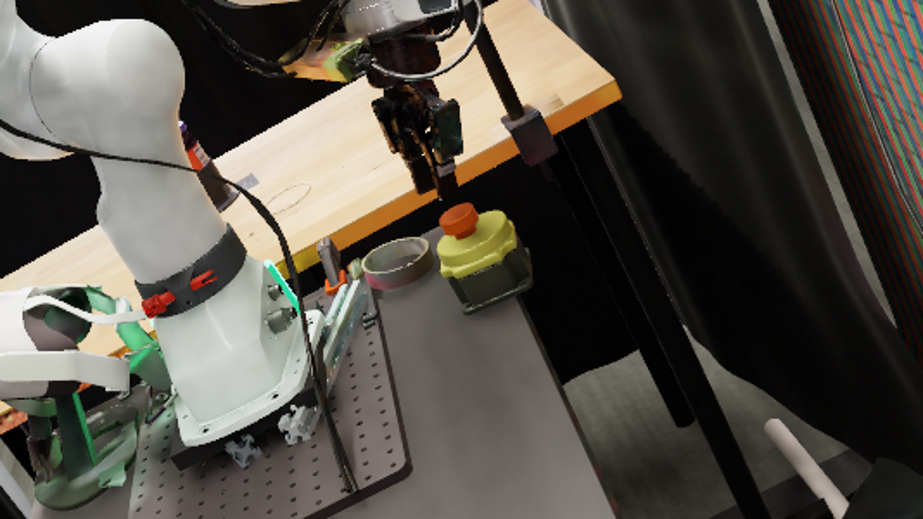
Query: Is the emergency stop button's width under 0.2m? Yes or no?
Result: yes
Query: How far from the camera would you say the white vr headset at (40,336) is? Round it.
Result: Roughly 1.4m from the viewpoint.
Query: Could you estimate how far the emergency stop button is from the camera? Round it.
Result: It's roughly 1.4m from the lens.
